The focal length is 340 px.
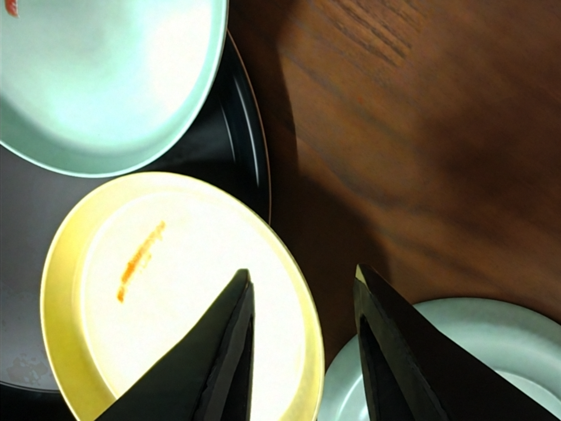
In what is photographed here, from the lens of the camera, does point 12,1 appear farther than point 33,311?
No

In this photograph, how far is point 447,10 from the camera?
0.567 feet

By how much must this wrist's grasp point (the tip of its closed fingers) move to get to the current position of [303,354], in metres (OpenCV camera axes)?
(0.006, 0.057, 0.084)

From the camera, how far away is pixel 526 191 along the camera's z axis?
189 mm

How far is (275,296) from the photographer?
0.18 metres

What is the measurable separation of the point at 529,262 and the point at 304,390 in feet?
0.48

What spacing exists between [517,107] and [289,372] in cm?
18.7

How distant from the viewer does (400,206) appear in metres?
0.20

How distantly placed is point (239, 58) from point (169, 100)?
0.144 ft

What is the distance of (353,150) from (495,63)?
83 mm

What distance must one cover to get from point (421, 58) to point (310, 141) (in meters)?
0.07

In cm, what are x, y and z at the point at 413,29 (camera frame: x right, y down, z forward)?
(6.9, -9.4, 17.7)

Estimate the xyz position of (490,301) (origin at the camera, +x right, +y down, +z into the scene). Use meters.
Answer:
(0.125, 0.054, 0.203)

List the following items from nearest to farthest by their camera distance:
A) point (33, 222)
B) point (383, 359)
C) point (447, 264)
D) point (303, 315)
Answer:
point (383, 359), point (303, 315), point (447, 264), point (33, 222)

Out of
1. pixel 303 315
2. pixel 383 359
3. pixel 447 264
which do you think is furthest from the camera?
pixel 447 264

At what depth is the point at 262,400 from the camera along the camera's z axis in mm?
194

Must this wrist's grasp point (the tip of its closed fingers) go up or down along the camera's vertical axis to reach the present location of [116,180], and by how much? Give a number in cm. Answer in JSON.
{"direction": "up", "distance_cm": 3.7}

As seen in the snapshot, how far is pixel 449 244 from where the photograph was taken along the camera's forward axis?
0.659 ft

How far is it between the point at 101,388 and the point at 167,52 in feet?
0.72

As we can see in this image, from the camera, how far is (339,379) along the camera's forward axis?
0.21 metres

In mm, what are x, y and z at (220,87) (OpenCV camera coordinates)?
(-34, -68, 190)

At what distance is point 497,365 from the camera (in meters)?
0.19

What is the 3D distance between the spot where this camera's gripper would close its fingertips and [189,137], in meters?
0.14

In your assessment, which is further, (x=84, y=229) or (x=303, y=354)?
(x=84, y=229)

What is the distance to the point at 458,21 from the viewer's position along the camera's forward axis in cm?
17.3

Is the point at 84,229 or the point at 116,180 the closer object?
the point at 116,180

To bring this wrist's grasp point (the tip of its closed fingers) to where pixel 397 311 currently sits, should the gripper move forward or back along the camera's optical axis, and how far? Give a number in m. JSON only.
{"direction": "back", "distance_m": 0.030}
